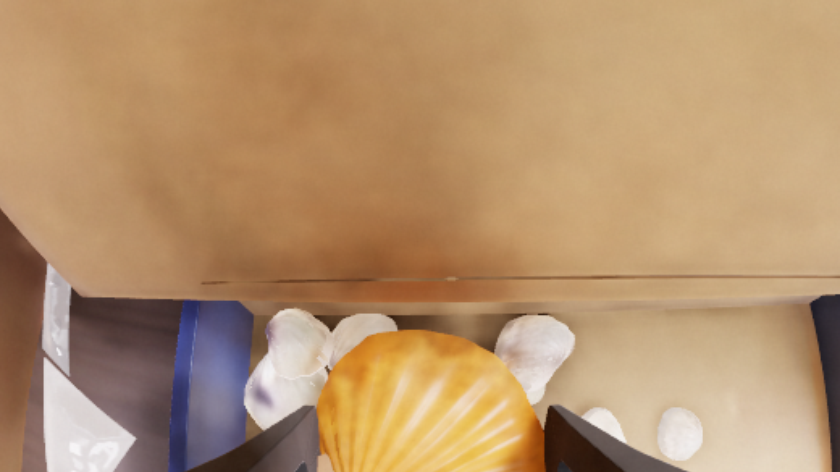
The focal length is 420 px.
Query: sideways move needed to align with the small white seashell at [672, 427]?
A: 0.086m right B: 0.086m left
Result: A: 0.086m right
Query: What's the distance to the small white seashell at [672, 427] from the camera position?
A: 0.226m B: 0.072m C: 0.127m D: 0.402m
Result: C: 0.127m
